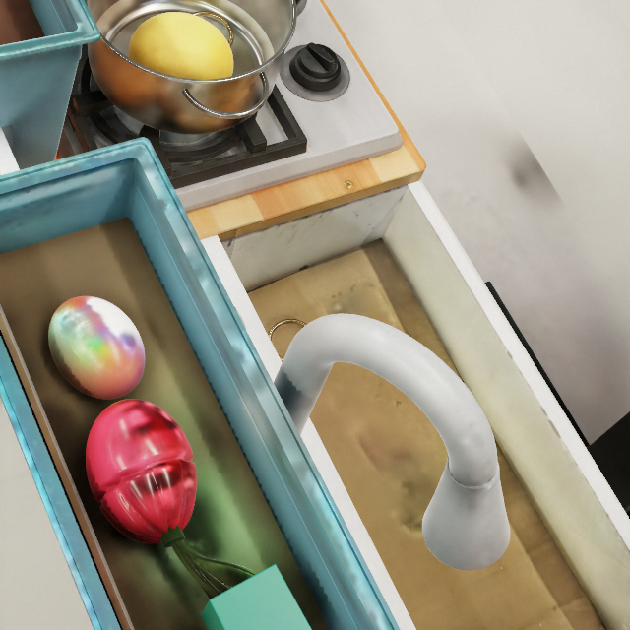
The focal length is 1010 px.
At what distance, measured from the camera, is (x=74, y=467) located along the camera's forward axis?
42.3 centimetres

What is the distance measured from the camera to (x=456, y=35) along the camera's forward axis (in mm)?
1584

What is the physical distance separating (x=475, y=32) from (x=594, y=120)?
233 millimetres

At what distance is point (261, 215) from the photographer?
65.7cm

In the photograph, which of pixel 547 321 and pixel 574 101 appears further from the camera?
pixel 574 101

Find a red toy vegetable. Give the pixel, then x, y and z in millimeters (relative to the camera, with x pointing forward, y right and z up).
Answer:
[153, 491], at (393, -63, -69)

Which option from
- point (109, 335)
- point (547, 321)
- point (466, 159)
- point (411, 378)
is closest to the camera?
point (411, 378)

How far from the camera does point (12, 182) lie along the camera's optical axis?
0.433 metres

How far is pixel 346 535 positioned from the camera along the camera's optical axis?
38.9 cm

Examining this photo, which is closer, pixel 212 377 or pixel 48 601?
pixel 212 377

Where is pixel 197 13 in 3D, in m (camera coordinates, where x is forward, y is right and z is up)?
(0.671, -0.078, 0.201)

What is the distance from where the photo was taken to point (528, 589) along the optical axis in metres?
0.666

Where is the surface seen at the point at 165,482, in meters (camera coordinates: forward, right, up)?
(0.395, -0.058, -0.066)

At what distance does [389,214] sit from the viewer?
0.733 meters

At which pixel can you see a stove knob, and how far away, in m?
(320, 74), 0.686 m

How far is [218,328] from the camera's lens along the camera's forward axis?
42.8 cm

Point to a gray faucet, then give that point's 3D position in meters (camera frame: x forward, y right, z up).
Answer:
(452, 526), at (0.414, 0.056, -0.087)

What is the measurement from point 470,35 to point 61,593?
103.7 centimetres

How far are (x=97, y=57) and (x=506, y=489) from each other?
39.0 centimetres

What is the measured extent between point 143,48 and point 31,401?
0.263 meters
